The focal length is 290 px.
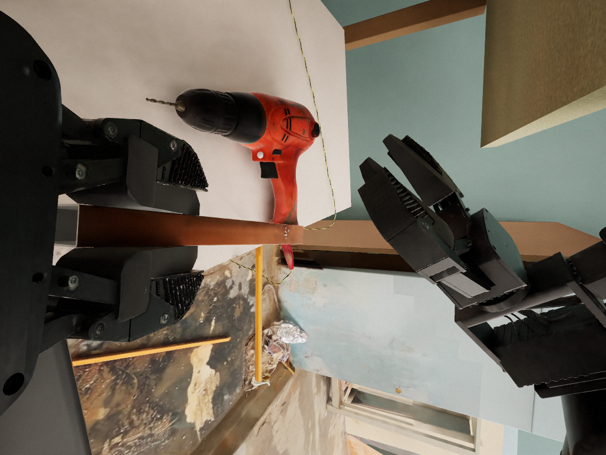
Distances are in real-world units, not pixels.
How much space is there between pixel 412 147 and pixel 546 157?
1138 millimetres

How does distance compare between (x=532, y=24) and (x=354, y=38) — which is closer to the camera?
(x=532, y=24)

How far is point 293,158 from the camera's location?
0.422m

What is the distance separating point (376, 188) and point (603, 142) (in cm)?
130.5

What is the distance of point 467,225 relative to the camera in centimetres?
25.9

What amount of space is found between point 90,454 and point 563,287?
72.9 cm

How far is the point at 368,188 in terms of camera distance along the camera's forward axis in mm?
208

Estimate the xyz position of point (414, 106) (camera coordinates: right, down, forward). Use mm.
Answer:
(495, -537, 1273)

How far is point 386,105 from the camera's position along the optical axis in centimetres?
132.7

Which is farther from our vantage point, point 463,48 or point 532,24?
point 463,48

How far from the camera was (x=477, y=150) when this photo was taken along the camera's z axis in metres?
1.173

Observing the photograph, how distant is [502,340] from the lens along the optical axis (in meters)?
0.278

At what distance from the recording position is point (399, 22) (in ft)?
3.145

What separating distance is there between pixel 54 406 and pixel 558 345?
0.663 metres

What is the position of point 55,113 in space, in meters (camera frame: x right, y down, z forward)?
(-0.057, -0.026, 0.066)

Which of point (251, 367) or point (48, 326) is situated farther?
point (251, 367)

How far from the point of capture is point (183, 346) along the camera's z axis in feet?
3.145
